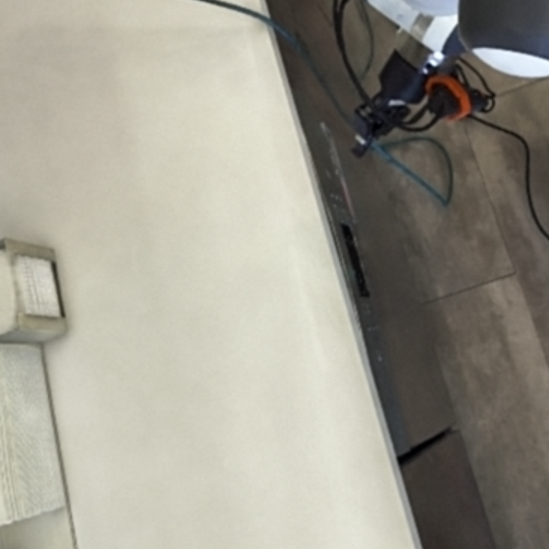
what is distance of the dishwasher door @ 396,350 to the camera 4.3 ft
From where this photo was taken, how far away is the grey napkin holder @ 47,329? 3.8 ft
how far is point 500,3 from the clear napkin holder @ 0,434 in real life 2.9 ft
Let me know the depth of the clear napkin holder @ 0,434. 3.6 ft
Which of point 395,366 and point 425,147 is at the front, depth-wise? Point 395,366
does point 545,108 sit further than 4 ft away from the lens Yep
